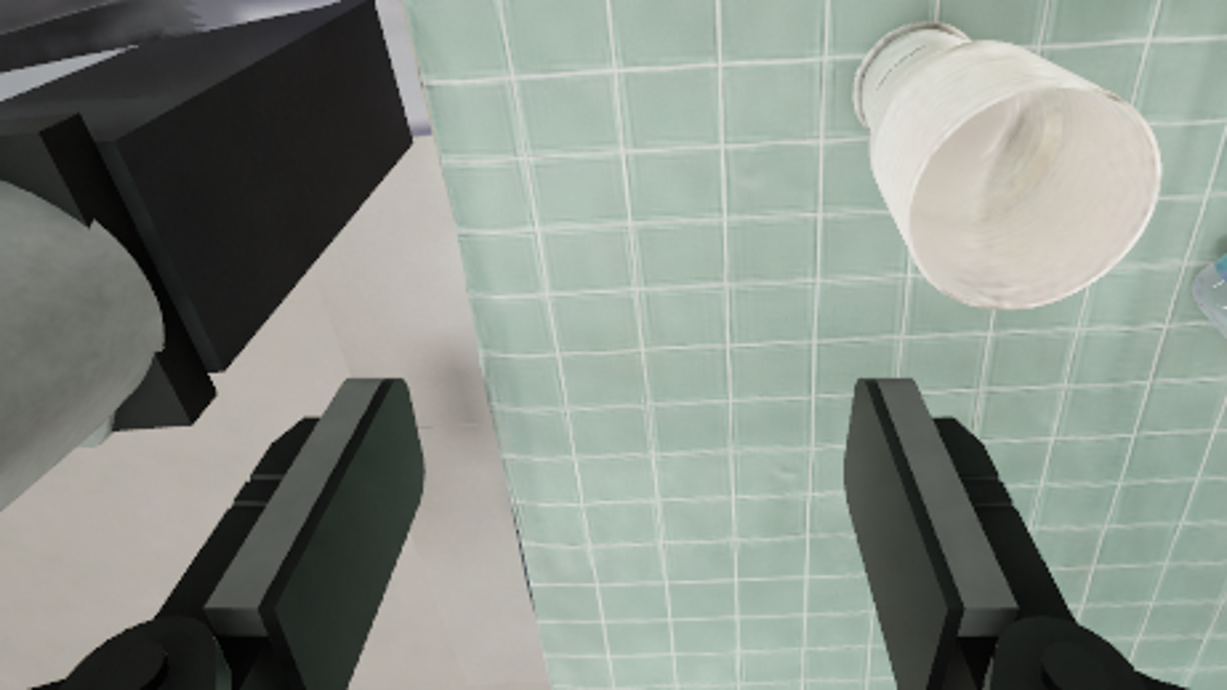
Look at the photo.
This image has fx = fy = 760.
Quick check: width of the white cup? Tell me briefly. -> About 79 mm, judging by the image.
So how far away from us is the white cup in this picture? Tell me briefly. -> The depth is 307 mm.
